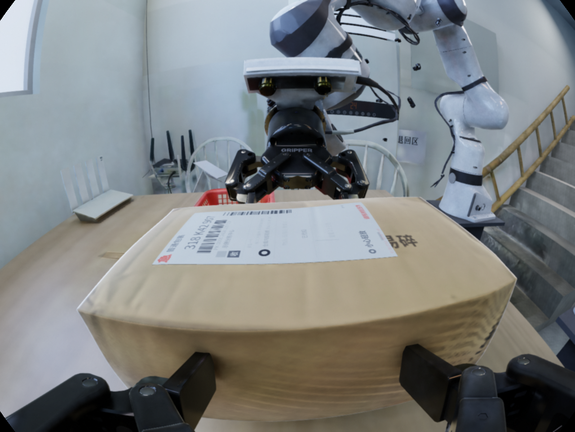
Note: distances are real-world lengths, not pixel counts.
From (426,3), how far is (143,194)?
167.2 centimetres

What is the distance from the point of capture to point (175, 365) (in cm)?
9.0

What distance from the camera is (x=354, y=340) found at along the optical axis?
84mm

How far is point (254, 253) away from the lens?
4.84 inches

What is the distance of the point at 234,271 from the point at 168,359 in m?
0.055

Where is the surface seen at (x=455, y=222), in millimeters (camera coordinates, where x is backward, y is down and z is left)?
(-148, 5, -125)

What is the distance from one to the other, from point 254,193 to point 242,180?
1.64 inches

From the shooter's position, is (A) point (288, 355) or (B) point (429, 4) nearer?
(A) point (288, 355)

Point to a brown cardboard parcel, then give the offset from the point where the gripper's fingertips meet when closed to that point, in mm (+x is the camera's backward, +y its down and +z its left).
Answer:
(307,304), offset (11, -36, 3)

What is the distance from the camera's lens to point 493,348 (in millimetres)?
208

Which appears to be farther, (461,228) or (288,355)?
(461,228)

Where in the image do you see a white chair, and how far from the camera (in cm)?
(379, 147), 81.8 cm

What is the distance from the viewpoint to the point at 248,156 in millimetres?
263

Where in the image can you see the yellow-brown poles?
(485, 172)

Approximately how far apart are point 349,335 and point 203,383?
60 mm

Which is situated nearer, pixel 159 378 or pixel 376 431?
pixel 159 378

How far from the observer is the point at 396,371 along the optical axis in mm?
95

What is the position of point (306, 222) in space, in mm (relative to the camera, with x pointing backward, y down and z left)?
(-152, 4, -12)

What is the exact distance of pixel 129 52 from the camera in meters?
0.973

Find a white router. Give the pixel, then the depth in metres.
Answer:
(112, 199), 0.718 metres

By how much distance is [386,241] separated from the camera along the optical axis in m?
0.128
